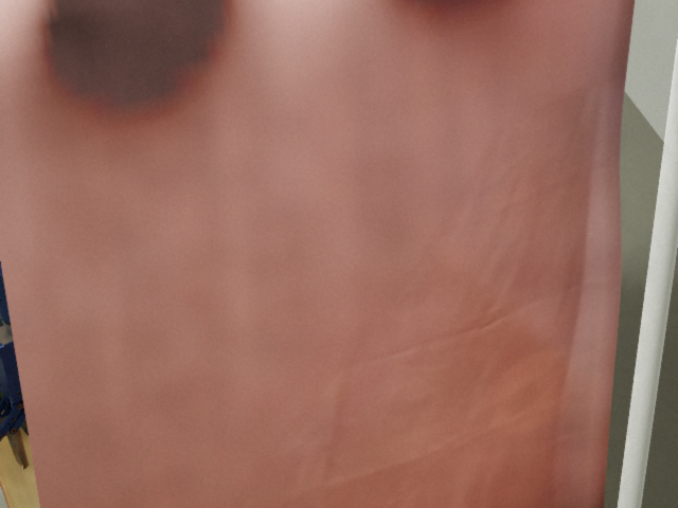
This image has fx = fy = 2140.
Camera distance of the spot at pixel (491, 58)? In m, please. A rough figure will do. Answer in JSON. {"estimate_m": 2.0}
Camera distance of the spot at pixel (295, 132)? In m, please. A rough figure will do. Answer in JSON. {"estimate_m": 1.9}
Camera distance of the spot at pixel (50, 358)? In m, please. A rough figure will do. Answer in JSON. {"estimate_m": 2.0}
Camera distance of the spot at pixel (370, 273)? In m, please. A rough figure will do. Answer in JSON. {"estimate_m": 2.1}
Camera distance of the spot at pixel (219, 405)? In m, please. A rough figure will do. Answer in JSON. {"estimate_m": 2.1}
